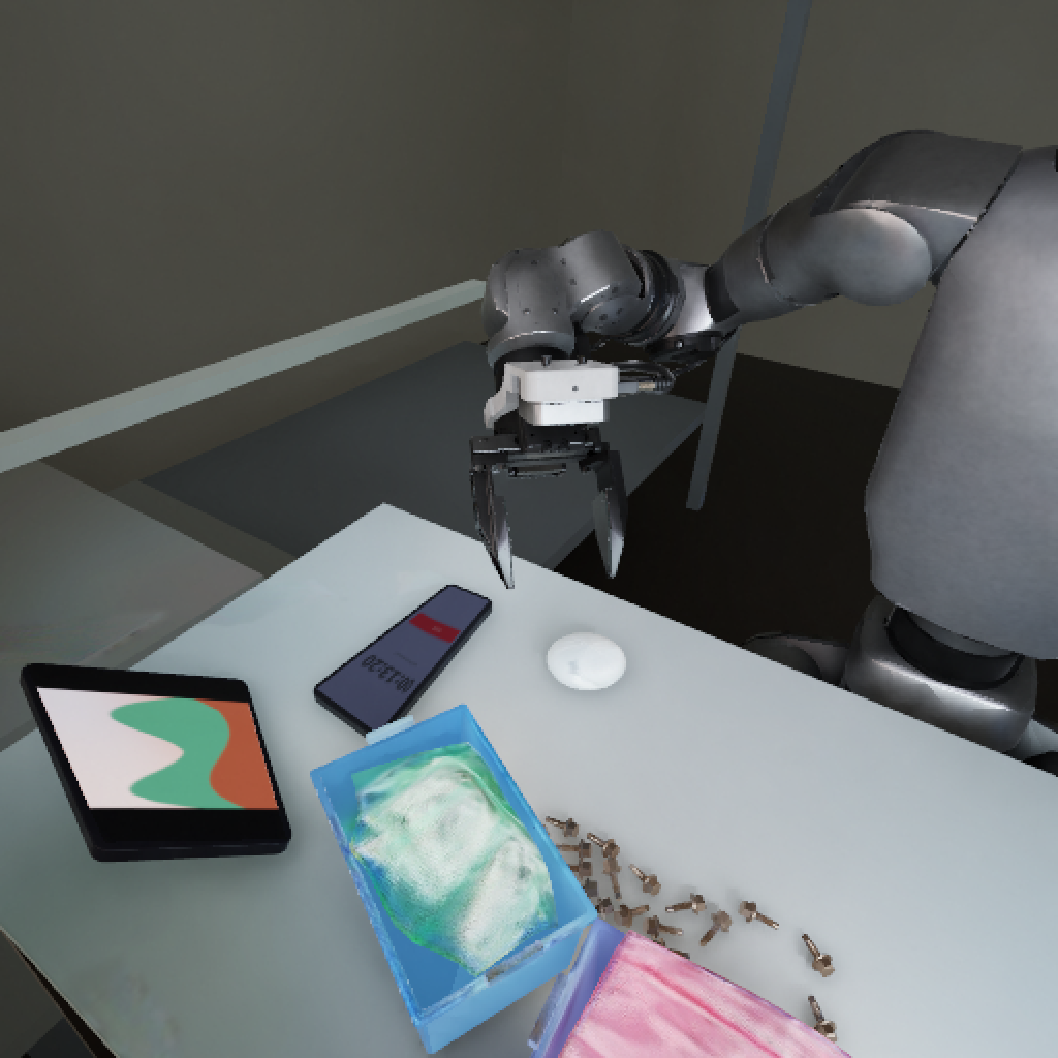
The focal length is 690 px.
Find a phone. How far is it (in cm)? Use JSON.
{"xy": [389, 660], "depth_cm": 50.7}
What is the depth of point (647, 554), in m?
1.932
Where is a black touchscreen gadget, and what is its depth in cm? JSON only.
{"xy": [143, 751], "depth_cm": 39.5}
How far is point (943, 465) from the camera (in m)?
0.416
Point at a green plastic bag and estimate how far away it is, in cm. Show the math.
Location: (430, 887)
Opposite edges: (379, 896), (516, 814)
Size in pixels = √((516 - 379)² + (896 - 814)²) = 160 px
Actual size ≈ 7.6 cm
Depth = focal length · actual size / size in pixels = 690 · 7.6 / 160 = 32.8 cm
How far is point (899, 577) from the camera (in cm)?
49.4
